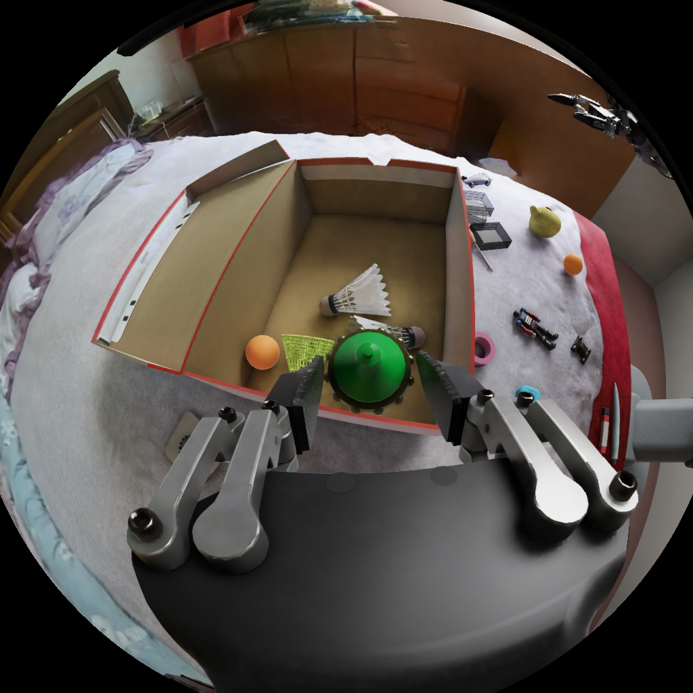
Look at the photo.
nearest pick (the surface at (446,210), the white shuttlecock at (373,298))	The white shuttlecock at (373,298)
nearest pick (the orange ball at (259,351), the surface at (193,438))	The surface at (193,438)
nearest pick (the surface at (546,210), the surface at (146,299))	The surface at (146,299)
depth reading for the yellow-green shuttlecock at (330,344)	27.0 centimeters
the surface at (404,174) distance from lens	28.8 centimeters
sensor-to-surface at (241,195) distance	29.3 centimeters
